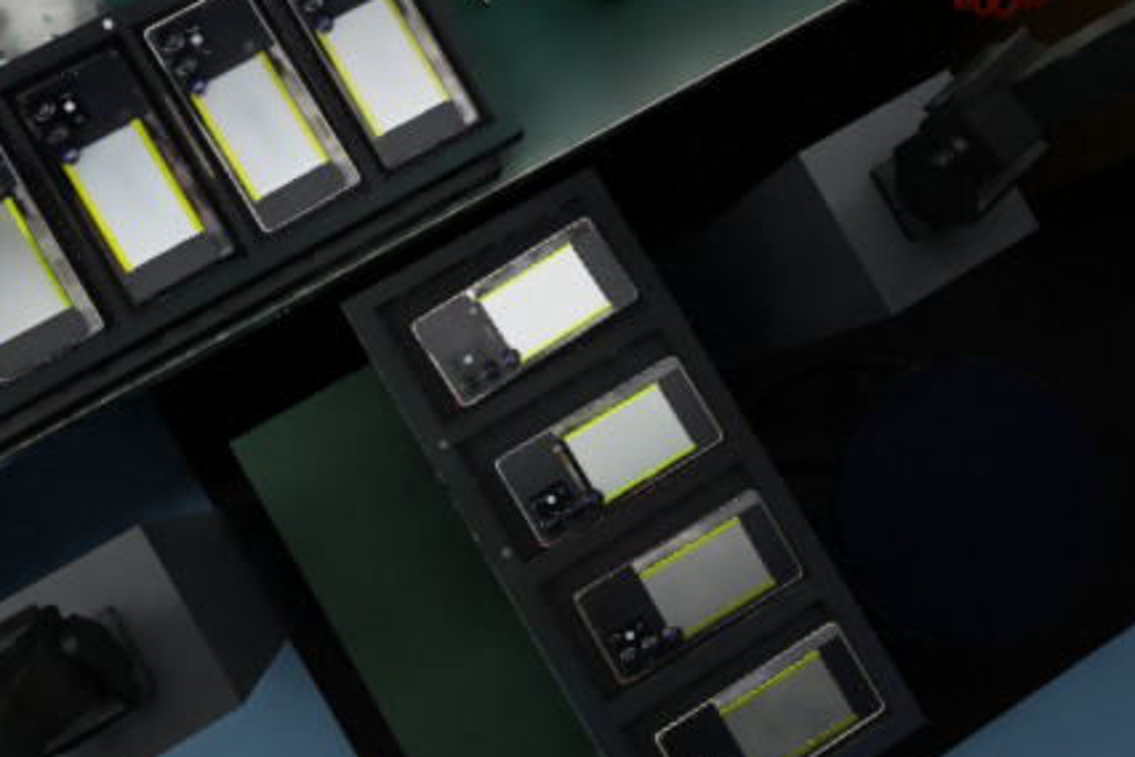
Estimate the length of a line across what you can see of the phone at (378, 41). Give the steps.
Actual span: about 7.7 cm
Edges: (328, 71), (420, 17)
Span in pixels = sqrt((420 - 328)^2 + (71 - 17)^2) = 107 px
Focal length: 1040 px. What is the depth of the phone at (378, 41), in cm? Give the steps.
Depth = focal length * actual span / span in pixels = 1040 * 7.7 / 107 = 74.8 cm
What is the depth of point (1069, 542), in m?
1.073
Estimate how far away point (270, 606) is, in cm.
98.1
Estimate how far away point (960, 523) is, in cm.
106.0
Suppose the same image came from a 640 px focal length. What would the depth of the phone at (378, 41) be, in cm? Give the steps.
Depth = focal length * actual span / span in pixels = 640 * 7.7 / 107 = 46.1 cm
